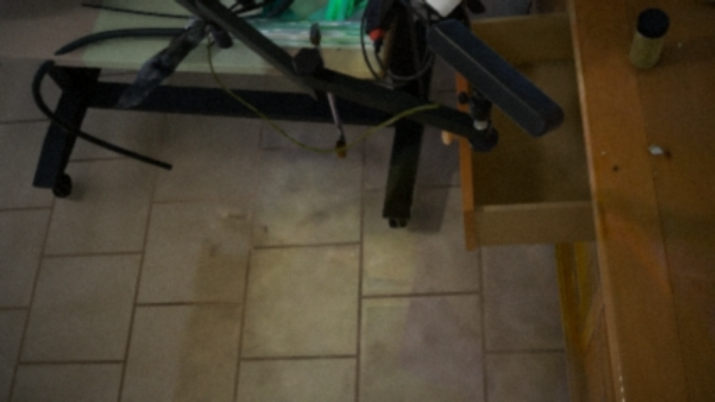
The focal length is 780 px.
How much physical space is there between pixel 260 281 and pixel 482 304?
593 millimetres

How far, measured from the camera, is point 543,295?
77.02 inches

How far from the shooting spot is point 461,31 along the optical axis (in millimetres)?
836

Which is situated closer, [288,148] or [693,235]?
[693,235]

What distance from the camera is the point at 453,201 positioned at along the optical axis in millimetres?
2114

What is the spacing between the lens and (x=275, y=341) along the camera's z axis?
2026mm

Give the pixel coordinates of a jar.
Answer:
(644, 57)

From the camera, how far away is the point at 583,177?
1.40m

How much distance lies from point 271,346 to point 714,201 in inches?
48.69

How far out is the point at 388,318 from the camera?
6.559 feet

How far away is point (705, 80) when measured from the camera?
1168mm

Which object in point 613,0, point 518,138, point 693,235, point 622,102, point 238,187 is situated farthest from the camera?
point 238,187

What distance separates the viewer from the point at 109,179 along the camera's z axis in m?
2.34

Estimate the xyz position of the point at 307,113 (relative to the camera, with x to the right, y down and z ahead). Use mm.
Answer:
(-136, -239, 2147)

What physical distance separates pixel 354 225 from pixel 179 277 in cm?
50.1

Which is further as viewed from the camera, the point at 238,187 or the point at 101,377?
the point at 238,187

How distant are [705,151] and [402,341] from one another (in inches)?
40.26

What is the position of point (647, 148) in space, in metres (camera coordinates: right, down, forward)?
(0.419, -0.076, 1.134)
